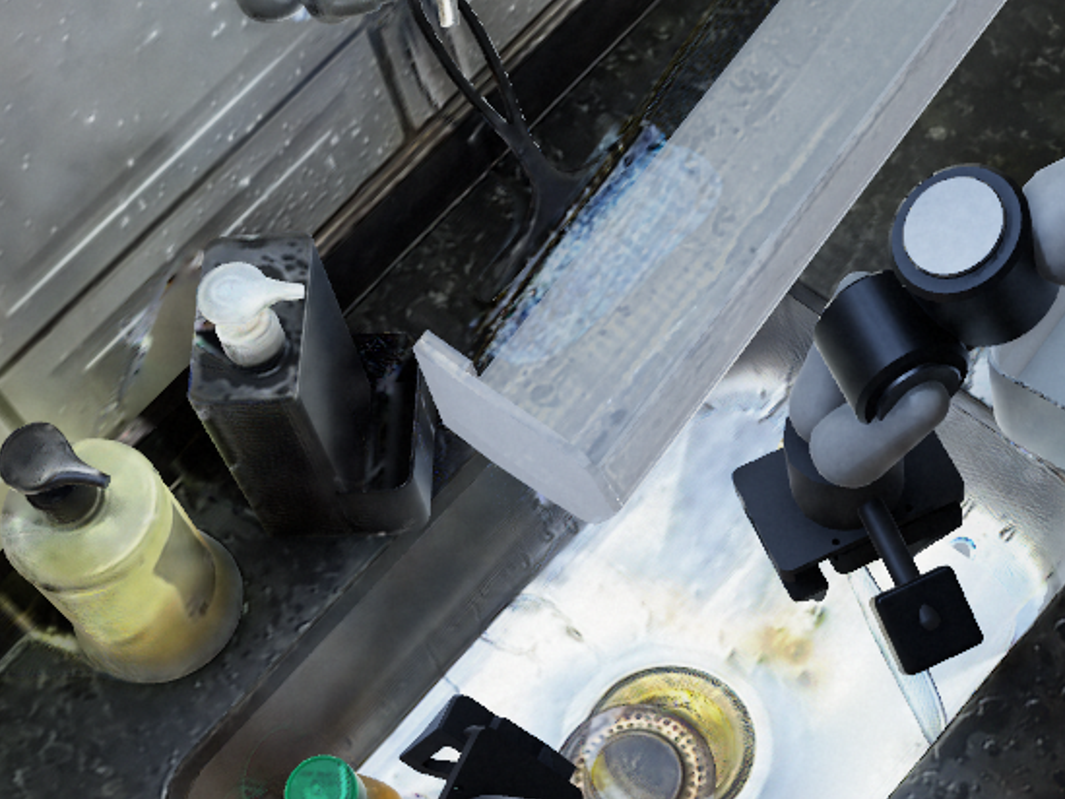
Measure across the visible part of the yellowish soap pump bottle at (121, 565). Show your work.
Actual size ≈ 7.5 cm
Endpoints: (62, 614), (186, 512)
Apparent size = √((186 - 62)² + (614 - 512)²) = 161 px
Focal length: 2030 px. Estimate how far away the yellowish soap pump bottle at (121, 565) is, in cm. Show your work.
Depth = focal length × actual size / apparent size = 2030 × 7.5 / 161 = 94.6 cm
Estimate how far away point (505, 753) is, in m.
0.891
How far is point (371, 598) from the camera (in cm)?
106.7
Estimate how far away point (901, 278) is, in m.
0.873
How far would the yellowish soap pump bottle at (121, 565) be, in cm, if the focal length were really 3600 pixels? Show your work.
Depth = focal length × actual size / apparent size = 3600 × 7.5 / 161 = 167.7 cm
